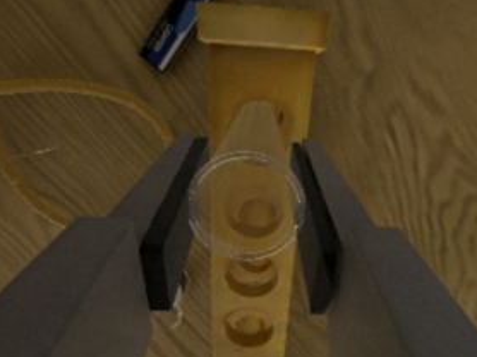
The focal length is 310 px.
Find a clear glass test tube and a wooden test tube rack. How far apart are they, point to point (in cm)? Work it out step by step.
Clear glass test tube: pixel (229, 211), depth ≈ 7.4 cm
Wooden test tube rack: pixel (242, 313), depth ≈ 26.5 cm
Difference in the image plane ≈ 9.3 cm
Depth difference = 26.5 − 7.4 = 19.1 cm
Straight-line distance = √(difference in the image plane² + depth difference²) = √(9.3² + 19.1²) = 21.2 cm
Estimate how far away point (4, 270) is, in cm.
31.0
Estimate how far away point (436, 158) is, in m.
0.278
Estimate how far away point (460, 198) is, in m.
0.293
